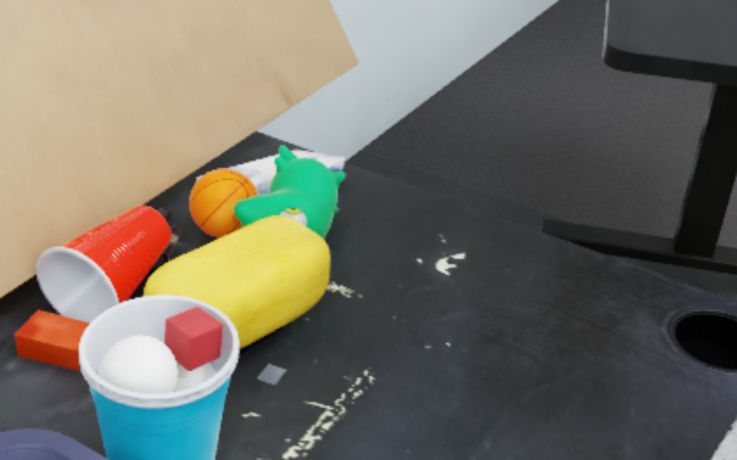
Depth reading at the orange block @ (x=58, y=340)? 75.9 centimetres
Tell me how far it is between the red party cup @ (x=95, y=287) and the teal cup @ (x=161, y=448). 26.5 centimetres
Which is further into the scene, the red party cup @ (x=95, y=287) or the red block @ (x=200, y=348)? the red party cup
camera distance: the spot at (x=265, y=63) less than the spot at (x=524, y=200)? (yes/no) yes
How far does the camera sit from the teal cup @ (x=161, y=448)? 59.7 centimetres
What's the z-distance of the spot at (x=492, y=362) from the camera? 80.3 centimetres
Does the spot at (x=151, y=310) sit beyond the 30 centimetres mark from the camera? (yes/no) yes
From the camera, how far is the spot at (x=659, y=202)? 249.5 centimetres
